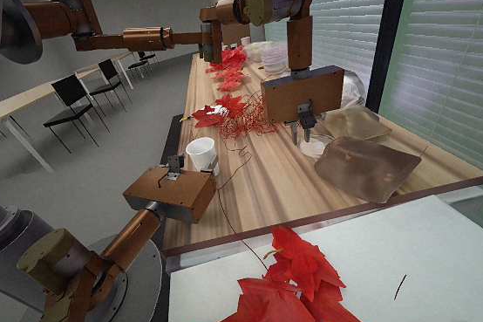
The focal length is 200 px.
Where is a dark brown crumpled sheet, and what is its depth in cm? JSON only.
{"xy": [383, 176], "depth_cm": 33.5}
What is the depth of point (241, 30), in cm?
183.8
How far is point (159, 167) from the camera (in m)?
0.43
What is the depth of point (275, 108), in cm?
41.4
